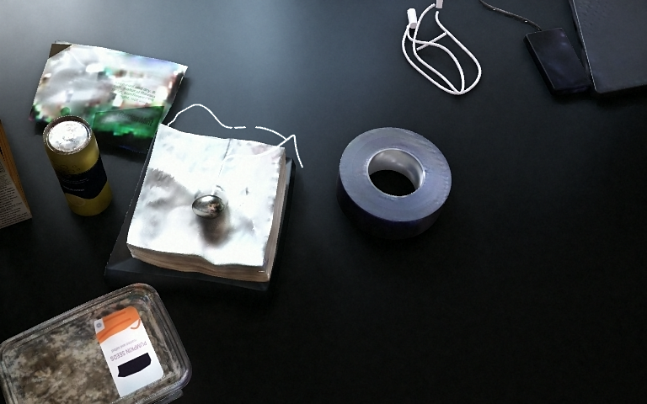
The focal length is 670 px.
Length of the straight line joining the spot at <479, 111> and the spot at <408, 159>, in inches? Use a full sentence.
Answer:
The straight-line distance between the spot at <479, 111> and the spot at <408, 159> is 7.3 inches.
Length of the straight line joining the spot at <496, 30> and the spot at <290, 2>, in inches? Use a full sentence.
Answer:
The straight-line distance between the spot at <496, 30> and the spot at <290, 2> is 14.0 inches.
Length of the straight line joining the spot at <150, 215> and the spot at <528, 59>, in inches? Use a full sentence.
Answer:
The straight-line distance between the spot at <150, 215> and the spot at <528, 59> is 26.7 inches.
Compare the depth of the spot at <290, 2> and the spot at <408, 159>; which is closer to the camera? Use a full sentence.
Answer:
Between the spot at <290, 2> and the spot at <408, 159>, the one that comes first in depth is the spot at <408, 159>.
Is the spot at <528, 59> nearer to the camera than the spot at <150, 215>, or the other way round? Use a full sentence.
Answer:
Of the spot at <150, 215> and the spot at <528, 59>, the camera is closer to the spot at <150, 215>.
